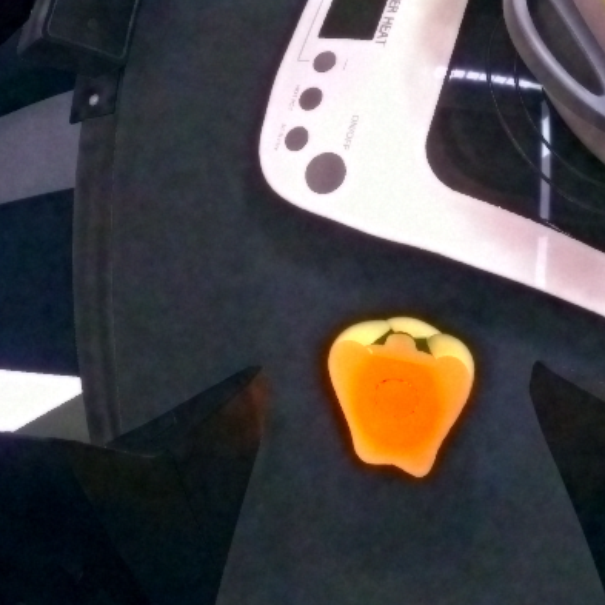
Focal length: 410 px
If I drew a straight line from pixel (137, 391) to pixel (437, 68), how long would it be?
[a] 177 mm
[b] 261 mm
a
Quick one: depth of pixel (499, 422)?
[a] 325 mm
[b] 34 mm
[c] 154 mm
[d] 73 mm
c
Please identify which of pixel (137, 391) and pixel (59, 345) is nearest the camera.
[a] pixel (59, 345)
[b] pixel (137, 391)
b
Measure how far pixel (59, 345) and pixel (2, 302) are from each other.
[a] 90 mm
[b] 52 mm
a
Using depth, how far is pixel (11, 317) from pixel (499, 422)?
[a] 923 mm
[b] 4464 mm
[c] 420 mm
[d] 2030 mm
c
